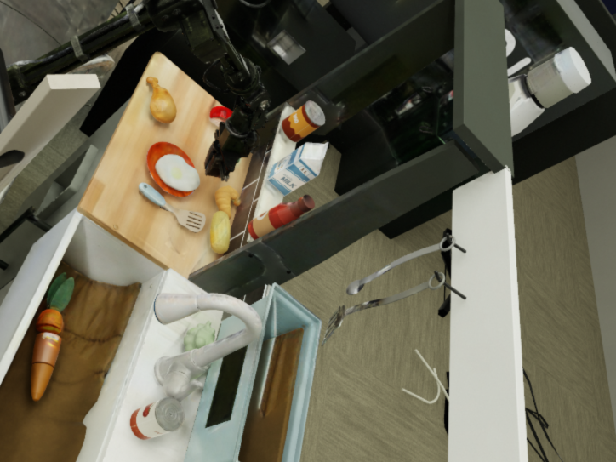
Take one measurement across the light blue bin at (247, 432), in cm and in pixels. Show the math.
Physical size ≈ 14.0 cm
Edge pixels: (205, 382), (309, 399)
Apparent size = √((309 - 205)² + (399 - 382)²) = 105 px
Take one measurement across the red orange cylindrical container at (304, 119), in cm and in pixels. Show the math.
Physical size ≈ 7.0 cm
Edge pixels: (285, 133), (321, 109)
Apparent size = √((321 - 285)² + (133 - 109)²) = 43 px
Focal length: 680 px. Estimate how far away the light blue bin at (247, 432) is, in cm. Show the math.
Depth = focal length · physical size / apparent size = 680 · 14.0 / 105 = 90.7 cm
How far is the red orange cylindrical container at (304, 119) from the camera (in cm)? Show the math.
Depth = focal length · physical size / apparent size = 680 · 7.0 / 43 = 110.7 cm
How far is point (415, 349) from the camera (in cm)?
242.6
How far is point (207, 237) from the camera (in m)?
1.085
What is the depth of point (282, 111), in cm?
112.8
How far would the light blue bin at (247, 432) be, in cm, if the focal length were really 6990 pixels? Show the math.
Depth = focal length · physical size / apparent size = 6990 · 14.0 / 105 = 932.0 cm
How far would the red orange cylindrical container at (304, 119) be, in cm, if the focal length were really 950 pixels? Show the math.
Depth = focal length · physical size / apparent size = 950 · 7.0 / 43 = 154.7 cm
